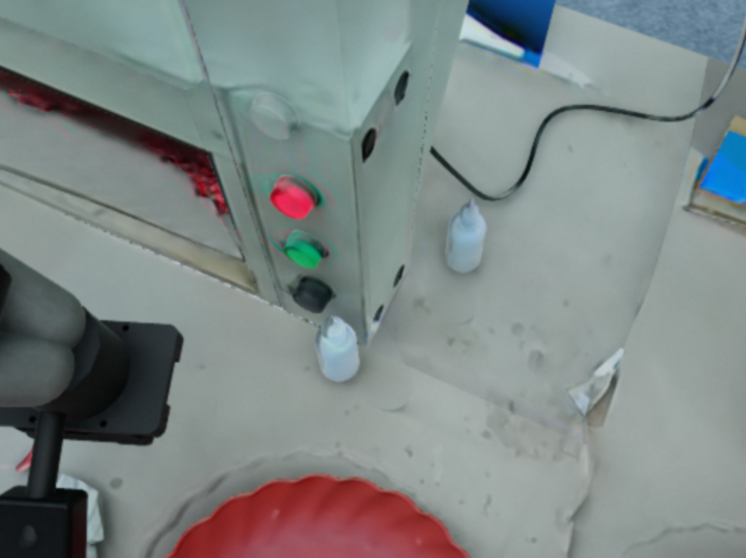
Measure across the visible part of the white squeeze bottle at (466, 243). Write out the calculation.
Actual size ≈ 3.2 cm
Opposite edges: (446, 239), (482, 246)
Apparent size = √((482 − 446)² + (246 − 239)²) = 37 px
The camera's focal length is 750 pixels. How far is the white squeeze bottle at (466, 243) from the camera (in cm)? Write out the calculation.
Depth = focal length × actual size ÷ apparent size = 750 × 3.2 ÷ 37 = 64.9 cm
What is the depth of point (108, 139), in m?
0.720
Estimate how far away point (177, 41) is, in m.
0.374
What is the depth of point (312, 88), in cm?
37.4
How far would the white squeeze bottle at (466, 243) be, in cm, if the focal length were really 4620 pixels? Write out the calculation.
Depth = focal length × actual size ÷ apparent size = 4620 × 3.2 ÷ 37 = 399.6 cm
